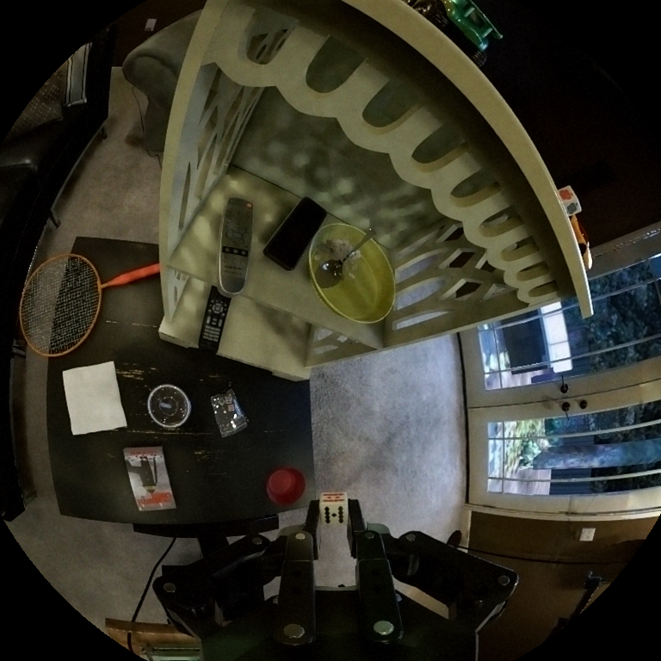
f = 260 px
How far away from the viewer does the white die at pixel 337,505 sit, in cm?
approx. 12.2 centimeters
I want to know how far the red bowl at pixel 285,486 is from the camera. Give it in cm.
approx. 67.5 centimeters
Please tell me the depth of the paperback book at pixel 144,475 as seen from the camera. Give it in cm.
approx. 46.0 centimeters
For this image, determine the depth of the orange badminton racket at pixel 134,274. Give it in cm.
approx. 55.5 centimeters
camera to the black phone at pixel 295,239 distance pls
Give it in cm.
approx. 38.4 centimeters
